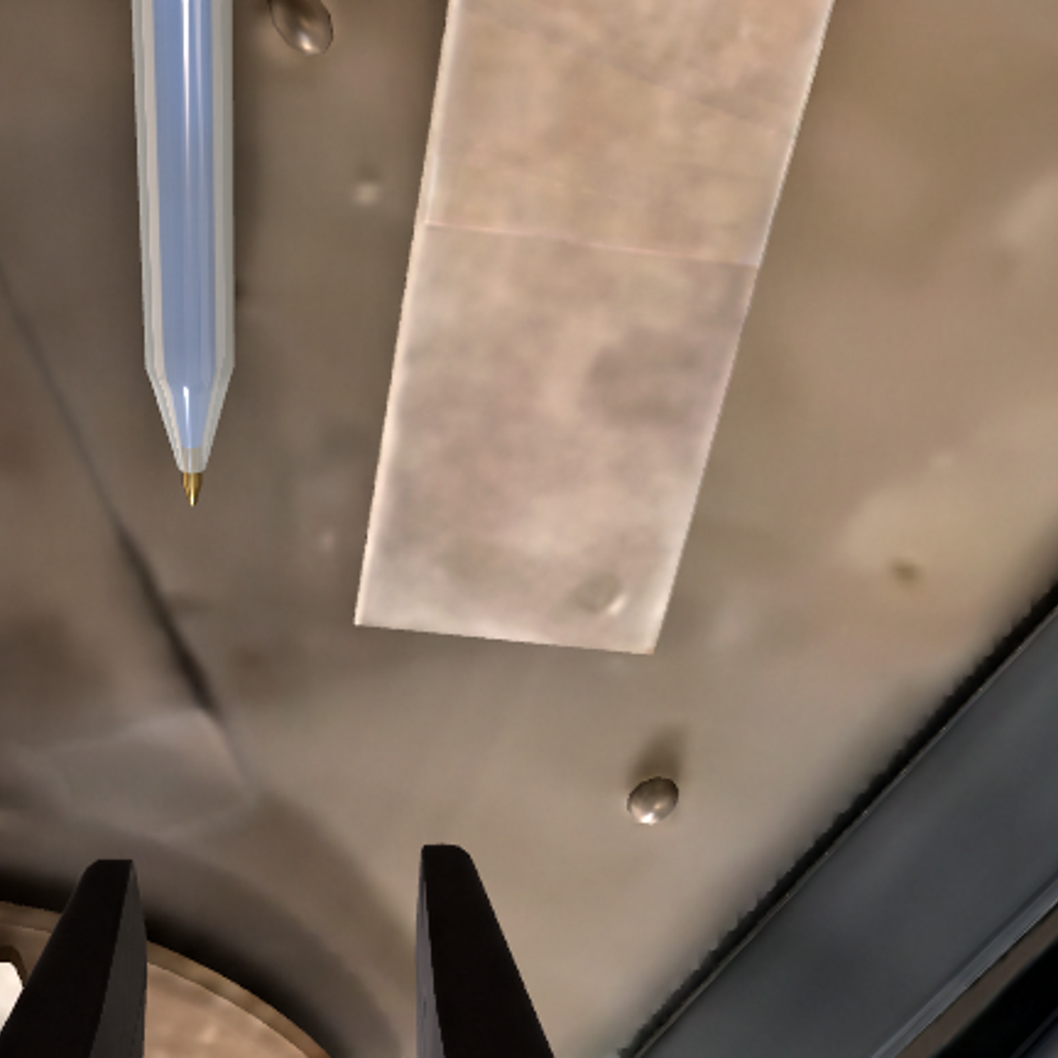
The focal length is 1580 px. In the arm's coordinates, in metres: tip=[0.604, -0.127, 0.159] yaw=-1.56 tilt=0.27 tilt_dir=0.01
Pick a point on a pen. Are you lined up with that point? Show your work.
Pen: at (170, 192)
Spot straight below the gripper: (298, 451)
Offset right in the picture ≈ -0.013 m
Offset up in the picture ≈ 0.035 m
Picture right, in the arm's axes = (cos(yaw), sin(yaw)) = (cos(-1.56), sin(-1.56)) = (0.011, -1.000)
Picture up, in the arm's axes = (-sin(yaw), cos(yaw)) = (1.000, 0.011)
Move = offset right · picture right + offset up · picture up = -0.013 · (0.011, -1.000) + 0.035 · (1.000, 0.011) = (0.035, 0.013) m
Target = tip + move = (0.604, -0.127) + (0.035, 0.013) = (0.639, -0.114) m
Distance to move = √(0.035² + 0.013²) = 0.037 m
Lined up (within 0.02 m)? 0.037 ≥ 0.02, so no
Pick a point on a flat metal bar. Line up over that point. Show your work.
Flat metal bar: at (537, 221)
Spot straight below the gripper: (298, 451)
Offset right in the picture ≈ 0.026 m
Offset up in the picture ≈ 0.030 m
Picture right, in the arm's axes = (cos(yaw), sin(yaw)) = (cos(-1.56), sin(-1.56)) = (0.011, -1.000)
Picture up, in the arm's axes = (-sin(yaw), cos(yaw)) = (1.000, 0.011)
Move = offset right · picture right + offset up · picture up = 0.026 · (0.011, -1.000) + 0.030 · (1.000, 0.011) = (0.030, -0.026) m
Target = tip + move = (0.604, -0.127) + (0.030, -0.026) = (0.634, -0.153) m
Distance to move = √(0.030² + (-0.026)²) = 0.040 m
Lined up before moving (within 0.02 m)? 0.040 ≥ 0.02, so no
